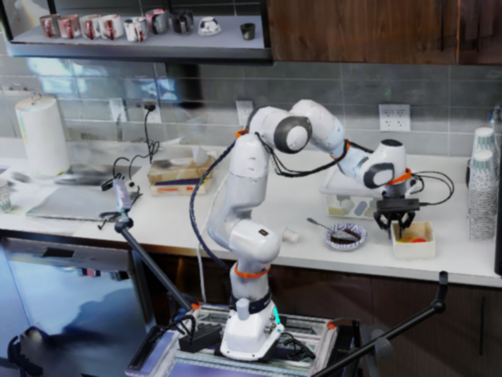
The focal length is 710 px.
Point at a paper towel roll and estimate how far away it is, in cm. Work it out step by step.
Position in the image: (51, 159)
Edges: (23, 139), (62, 129)
Size in the image = √((62 − 23)² + (139 − 129)²) = 40 px
Actual size ≈ 17.9 cm
Depth = focal length × actual size / size in the image = 710 × 17.9 / 40 = 317.7 cm
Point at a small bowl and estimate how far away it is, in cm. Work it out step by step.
Position in the image: (209, 24)
Edges: (199, 26), (219, 26)
Size in the image = 219 − 199 = 20 px
Actual size ≈ 7.4 cm
Depth = focal length × actual size / size in the image = 710 × 7.4 / 20 = 262.7 cm
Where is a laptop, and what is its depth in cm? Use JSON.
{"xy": [95, 206], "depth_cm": 292.8}
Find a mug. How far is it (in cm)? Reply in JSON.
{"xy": [70, 27], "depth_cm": 267.8}
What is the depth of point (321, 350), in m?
2.12
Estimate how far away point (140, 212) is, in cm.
286.7
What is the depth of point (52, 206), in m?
2.98
